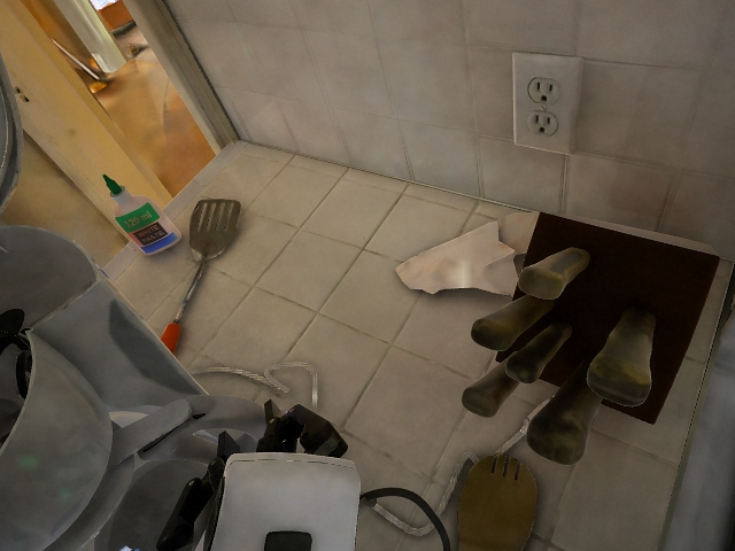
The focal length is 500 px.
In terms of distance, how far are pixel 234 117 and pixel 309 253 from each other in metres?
0.325

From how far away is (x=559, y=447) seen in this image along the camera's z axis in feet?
0.735

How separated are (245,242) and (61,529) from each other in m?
0.485

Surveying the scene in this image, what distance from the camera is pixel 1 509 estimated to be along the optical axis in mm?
258

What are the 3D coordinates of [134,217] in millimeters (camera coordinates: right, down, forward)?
(-328, -82, 725)

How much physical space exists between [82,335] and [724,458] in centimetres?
53.7

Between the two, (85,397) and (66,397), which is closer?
(66,397)

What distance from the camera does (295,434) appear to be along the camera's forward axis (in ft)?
1.278

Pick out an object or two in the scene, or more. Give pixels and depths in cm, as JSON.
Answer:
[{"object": "crumpled off-white sheet", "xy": [453, 264], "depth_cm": 60.7}, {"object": "wooden utensil", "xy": [507, 503], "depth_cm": 44.8}, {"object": "glue bottle", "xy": [146, 234], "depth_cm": 75.1}, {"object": "slotted turner", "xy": [221, 239], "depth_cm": 75.7}, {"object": "knife", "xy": [532, 279], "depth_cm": 25.1}]

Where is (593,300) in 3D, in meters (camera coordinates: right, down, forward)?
(0.156, 0.017, 0.340)

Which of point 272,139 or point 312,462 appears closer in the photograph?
point 312,462

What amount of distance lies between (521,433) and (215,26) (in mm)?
661

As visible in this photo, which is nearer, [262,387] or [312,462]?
[312,462]

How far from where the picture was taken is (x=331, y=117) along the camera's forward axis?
0.729 m

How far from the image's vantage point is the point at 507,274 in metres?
0.568

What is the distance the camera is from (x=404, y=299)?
24.37 inches

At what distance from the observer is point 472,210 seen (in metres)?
0.679

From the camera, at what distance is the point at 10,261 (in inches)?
15.70
